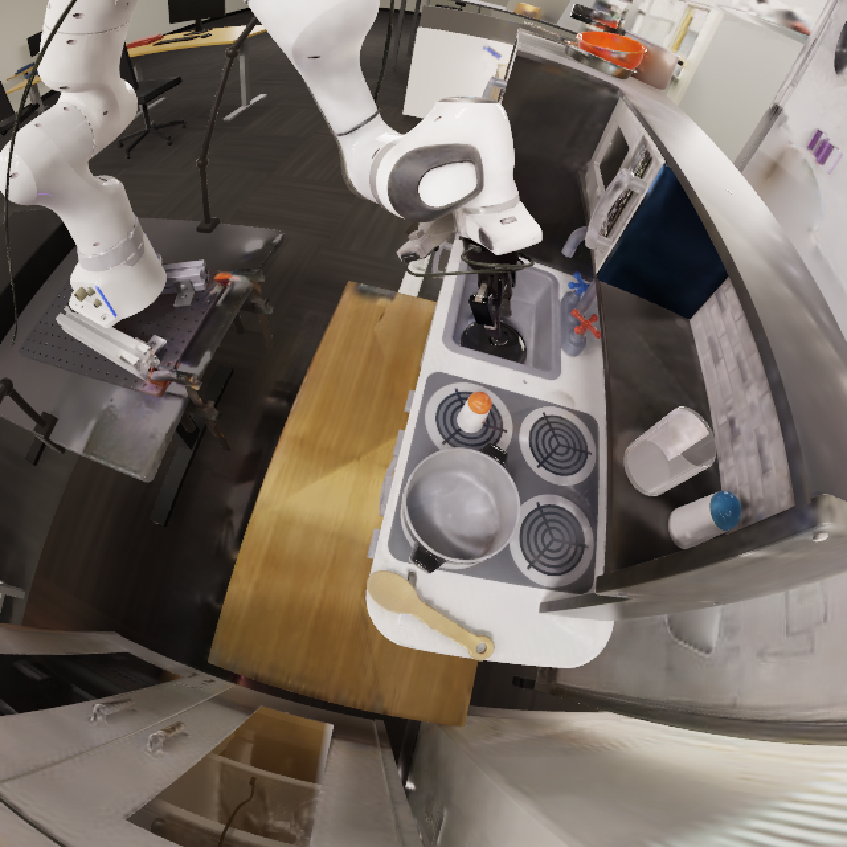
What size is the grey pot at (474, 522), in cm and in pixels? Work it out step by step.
Real size ≈ 12.9 cm
Edge pixels: (401, 519), (518, 493)
Size in the image = sqrt((518 - 401)^2 + (519 - 493)^2) = 120 px
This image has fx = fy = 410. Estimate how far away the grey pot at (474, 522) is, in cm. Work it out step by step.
Depth = focal length * real size / size in the image = 410 * 12.9 / 120 = 44.1 cm
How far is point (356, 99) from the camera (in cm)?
36.6
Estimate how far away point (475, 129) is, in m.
0.36
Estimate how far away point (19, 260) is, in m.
0.61
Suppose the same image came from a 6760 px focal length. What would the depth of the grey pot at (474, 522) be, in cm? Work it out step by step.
Depth = focal length * real size / size in the image = 6760 * 12.9 / 120 = 726.7 cm
